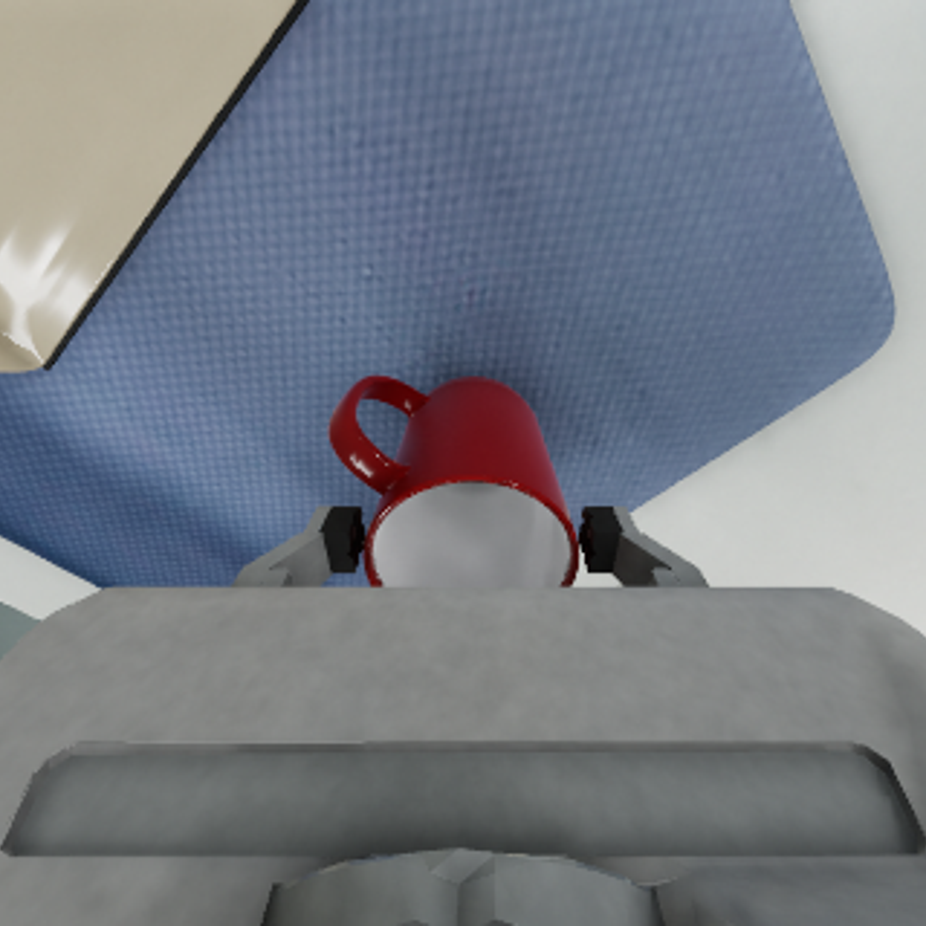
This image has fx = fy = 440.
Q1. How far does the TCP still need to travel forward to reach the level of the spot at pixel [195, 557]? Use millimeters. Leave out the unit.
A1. 70

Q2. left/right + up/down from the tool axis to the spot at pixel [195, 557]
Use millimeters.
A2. 167 to the left, 83 down

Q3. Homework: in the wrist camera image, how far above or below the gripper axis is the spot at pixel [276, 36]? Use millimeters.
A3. 147 up

